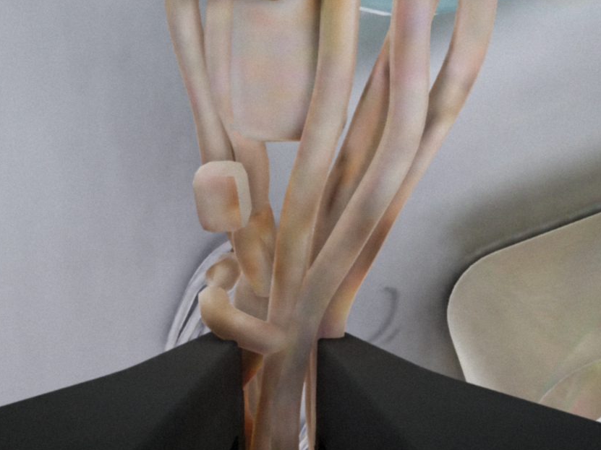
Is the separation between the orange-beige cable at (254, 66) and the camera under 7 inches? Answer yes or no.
yes
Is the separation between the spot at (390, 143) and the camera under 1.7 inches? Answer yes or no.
no
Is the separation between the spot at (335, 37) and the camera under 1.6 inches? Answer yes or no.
no
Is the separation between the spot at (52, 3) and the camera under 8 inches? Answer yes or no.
no
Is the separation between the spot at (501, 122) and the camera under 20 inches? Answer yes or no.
yes
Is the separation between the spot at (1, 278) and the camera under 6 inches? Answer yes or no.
no
